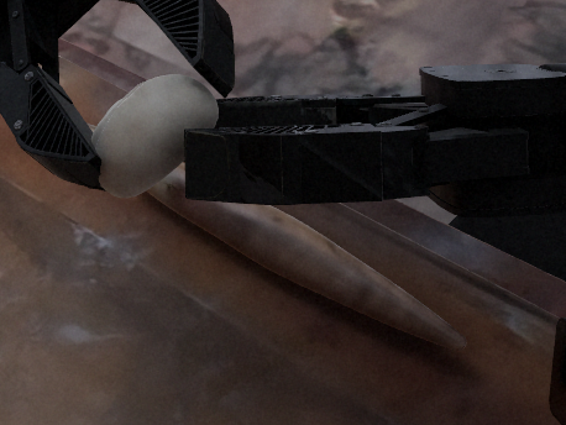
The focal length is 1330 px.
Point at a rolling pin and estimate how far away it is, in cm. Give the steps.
Location: (305, 251)
Edges: (296, 283), (324, 237)
Size in pixels = √((324 − 296)² + (283 − 237)²) = 54 px
True size ≈ 3.0 cm
Depth = focal length × true size / size in pixels = 1330 × 3.0 / 54 = 73.9 cm
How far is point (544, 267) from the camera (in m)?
1.244
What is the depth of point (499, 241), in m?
1.278
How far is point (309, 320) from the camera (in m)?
0.726
